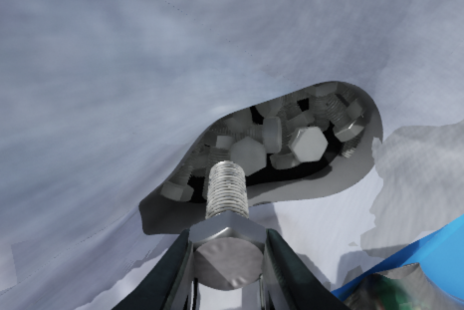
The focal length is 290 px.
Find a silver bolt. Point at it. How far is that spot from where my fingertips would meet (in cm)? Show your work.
Where the fingertips would meet: pixel (227, 246), depth ≈ 9.7 cm
Silver bolt: pixel (232, 234), depth ≈ 8.2 cm
Forward = object depth − fingertip depth = 8.2 − 9.7 = -1.5 cm
Right of the fingertips ≈ 0.2 cm
Down from the fingertips ≈ -0.8 cm
Distance = √(forward² + right² + down²) = √((-1.5)² + 0.2² + (-0.8)²) = 1.7 cm
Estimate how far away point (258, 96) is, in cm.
16.3
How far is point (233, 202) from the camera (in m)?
0.102
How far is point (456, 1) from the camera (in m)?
0.111
